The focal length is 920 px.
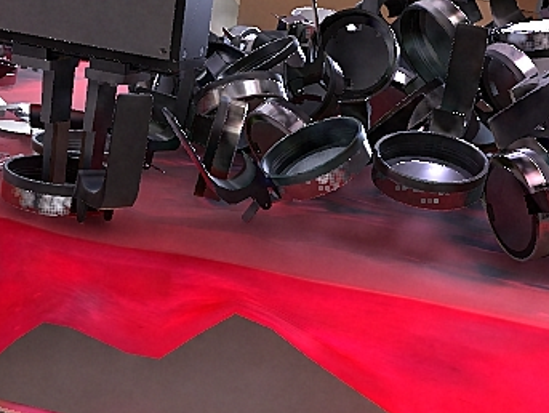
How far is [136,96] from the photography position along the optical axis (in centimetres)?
51.2

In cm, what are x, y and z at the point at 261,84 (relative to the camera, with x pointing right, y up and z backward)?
(-0.9, 9.1, -68.0)

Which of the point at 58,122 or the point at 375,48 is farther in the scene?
the point at 375,48

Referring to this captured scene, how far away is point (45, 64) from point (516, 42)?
1.104 ft

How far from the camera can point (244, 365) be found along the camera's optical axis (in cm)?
54.5

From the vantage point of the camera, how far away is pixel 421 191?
55.3 cm

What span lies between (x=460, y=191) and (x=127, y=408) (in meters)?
0.239

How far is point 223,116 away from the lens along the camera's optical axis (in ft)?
2.020

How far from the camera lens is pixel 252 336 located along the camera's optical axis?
540 mm

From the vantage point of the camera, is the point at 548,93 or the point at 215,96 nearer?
the point at 548,93

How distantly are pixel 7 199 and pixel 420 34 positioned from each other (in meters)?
0.329

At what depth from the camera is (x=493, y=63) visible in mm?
695

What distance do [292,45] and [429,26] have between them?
107 millimetres

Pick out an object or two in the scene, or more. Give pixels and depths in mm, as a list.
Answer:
- handle ring [106, 181]: 520 mm
- dark tabbed ring [335, 165]: 570 mm

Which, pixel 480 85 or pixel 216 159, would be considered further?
pixel 480 85

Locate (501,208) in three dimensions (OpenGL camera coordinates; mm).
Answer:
(150, -2, -608)

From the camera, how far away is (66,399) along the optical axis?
0.571 meters

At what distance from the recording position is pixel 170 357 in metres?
0.552
